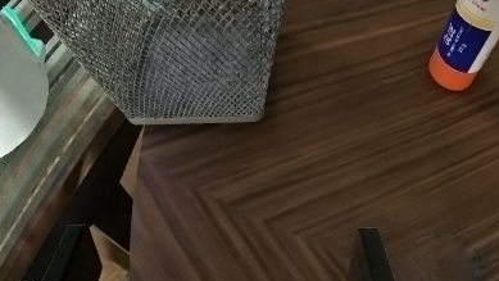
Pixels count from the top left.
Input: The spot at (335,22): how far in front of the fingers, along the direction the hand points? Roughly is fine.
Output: 13 cm
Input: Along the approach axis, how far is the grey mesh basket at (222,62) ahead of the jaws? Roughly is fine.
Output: 4 cm
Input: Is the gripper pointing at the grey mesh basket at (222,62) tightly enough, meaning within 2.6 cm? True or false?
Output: false
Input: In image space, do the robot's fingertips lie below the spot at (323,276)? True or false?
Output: false
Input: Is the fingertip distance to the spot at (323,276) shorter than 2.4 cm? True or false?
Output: false
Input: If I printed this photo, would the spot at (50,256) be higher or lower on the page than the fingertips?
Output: lower
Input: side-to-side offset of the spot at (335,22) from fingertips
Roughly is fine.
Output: 6 cm to the right
